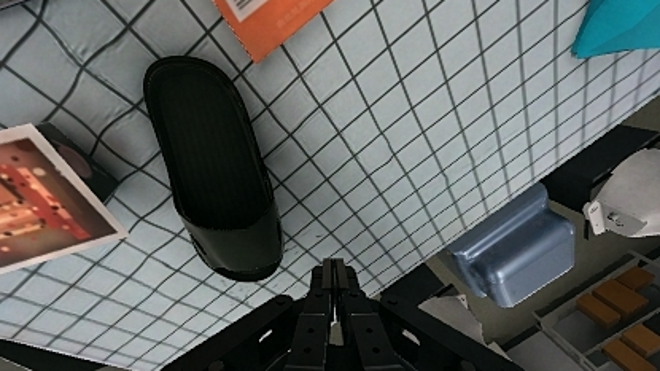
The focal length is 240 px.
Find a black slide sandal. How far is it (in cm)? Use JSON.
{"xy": [212, 137], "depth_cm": 24.3}
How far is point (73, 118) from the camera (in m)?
0.22
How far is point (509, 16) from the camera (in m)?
0.27
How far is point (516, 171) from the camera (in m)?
0.41
